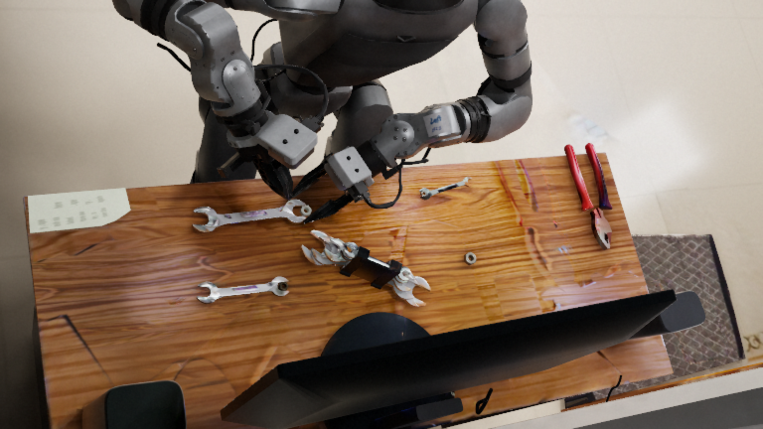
**Question:** The white flat block — how wide is it in reality (millimetres)?
**Answer:** 50 mm

**Question:** Which one is deeper in the image, the red handled pliers at (603, 240) or the white flat block?
**Answer:** the red handled pliers

**Question:** If you stretched a string from the white flat block at (102, 213) straight to the red handled pliers at (603, 240), how long would it be (millimetres)?
**Answer:** 784 mm

